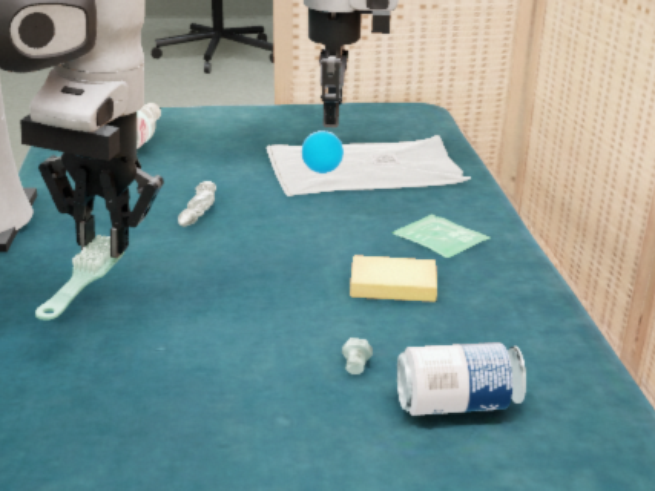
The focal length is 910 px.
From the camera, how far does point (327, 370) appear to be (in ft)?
3.049

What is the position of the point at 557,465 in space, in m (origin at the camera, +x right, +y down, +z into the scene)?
(0.204, 0.195, 0.806)

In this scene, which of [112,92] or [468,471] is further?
[112,92]

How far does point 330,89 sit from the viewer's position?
1.369 meters

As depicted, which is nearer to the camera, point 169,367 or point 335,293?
point 169,367

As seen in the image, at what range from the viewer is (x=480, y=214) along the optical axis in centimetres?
126.4

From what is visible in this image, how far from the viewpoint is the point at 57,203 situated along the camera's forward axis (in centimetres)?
99.1

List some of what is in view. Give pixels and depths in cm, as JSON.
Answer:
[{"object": "bag", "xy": [430, 157], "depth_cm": 142.7}, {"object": "light green brush", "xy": [95, 258], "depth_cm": 98.6}, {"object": "green packet", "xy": [451, 240], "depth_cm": 118.4}, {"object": "bolt", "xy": [355, 350], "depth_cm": 92.4}, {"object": "blue ball", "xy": [319, 154], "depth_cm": 133.4}, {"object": "yellow sponge", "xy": [378, 273], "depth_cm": 106.7}]

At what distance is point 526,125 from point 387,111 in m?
0.276

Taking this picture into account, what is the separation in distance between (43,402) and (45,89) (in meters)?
0.299

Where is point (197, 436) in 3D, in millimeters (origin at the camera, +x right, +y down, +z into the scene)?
(-119, 174, 836)

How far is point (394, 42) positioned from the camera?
1650 mm

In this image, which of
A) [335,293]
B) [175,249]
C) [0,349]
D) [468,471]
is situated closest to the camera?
[468,471]

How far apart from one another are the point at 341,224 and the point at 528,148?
0.631 metres

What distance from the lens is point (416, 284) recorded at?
104.6cm

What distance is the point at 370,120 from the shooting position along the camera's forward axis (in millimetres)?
1594

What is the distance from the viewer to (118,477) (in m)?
0.786

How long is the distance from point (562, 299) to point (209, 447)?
0.464 metres
